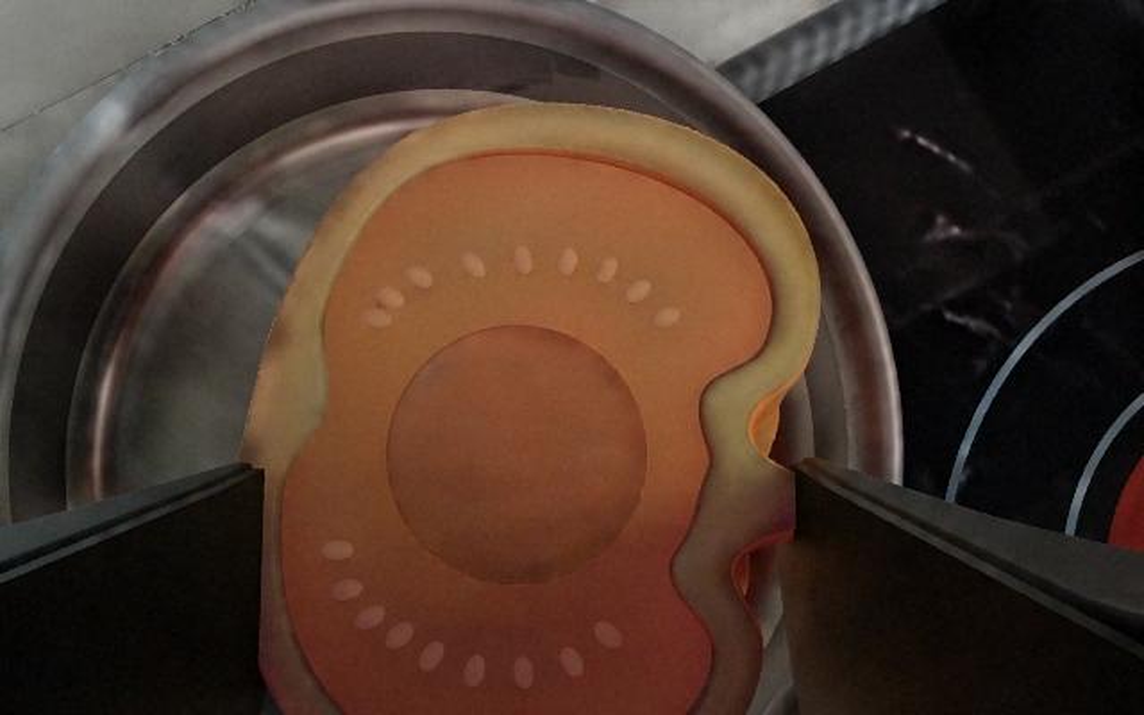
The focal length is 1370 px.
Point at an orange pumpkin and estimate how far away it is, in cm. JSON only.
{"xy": [646, 279], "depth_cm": 11.7}
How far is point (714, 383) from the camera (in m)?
0.115
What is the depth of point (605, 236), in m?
0.118
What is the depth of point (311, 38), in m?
0.145
